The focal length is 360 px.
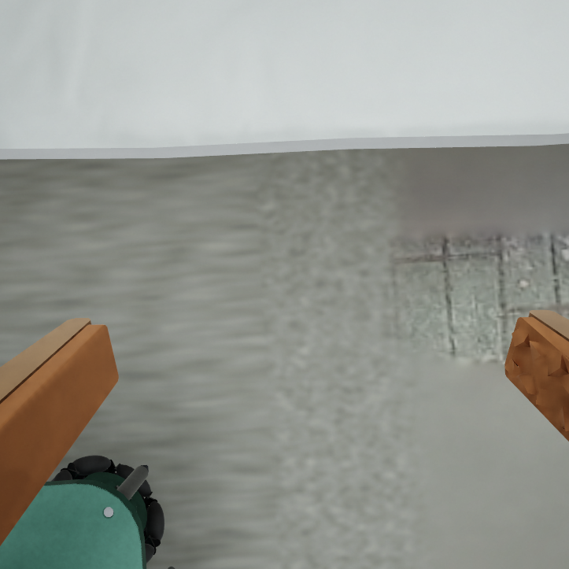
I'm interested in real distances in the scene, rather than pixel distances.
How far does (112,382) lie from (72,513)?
0.449m

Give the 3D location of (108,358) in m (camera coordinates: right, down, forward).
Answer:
(-0.032, 0.013, 0.064)

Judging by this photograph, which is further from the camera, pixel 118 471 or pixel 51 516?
pixel 118 471

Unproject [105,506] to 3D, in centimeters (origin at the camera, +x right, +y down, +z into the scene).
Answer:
(-19.8, 24.6, 38.8)

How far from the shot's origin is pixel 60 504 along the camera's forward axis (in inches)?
15.30

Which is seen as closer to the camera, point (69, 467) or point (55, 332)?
point (55, 332)

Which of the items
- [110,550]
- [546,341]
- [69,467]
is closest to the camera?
[546,341]

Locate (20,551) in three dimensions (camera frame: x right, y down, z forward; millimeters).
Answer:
(-292, 296, 387)

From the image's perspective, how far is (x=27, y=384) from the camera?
4.7 cm

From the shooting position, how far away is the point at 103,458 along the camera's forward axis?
1.901 ft

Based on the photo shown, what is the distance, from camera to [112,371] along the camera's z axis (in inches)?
2.57

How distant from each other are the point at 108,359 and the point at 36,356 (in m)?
0.013

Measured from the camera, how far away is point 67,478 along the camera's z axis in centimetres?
49.7

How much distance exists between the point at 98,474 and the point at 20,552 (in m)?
0.167

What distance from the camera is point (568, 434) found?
0.052 meters

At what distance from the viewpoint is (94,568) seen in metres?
0.386

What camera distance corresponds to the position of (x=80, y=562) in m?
0.386

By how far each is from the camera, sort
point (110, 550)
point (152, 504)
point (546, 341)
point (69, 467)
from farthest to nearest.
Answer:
point (152, 504)
point (69, 467)
point (110, 550)
point (546, 341)

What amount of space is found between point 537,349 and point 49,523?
0.515 m

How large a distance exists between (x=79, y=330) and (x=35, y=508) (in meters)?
0.474

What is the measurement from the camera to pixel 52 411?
0.048 meters

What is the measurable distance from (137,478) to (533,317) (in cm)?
51.1

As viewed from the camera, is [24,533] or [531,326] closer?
[531,326]
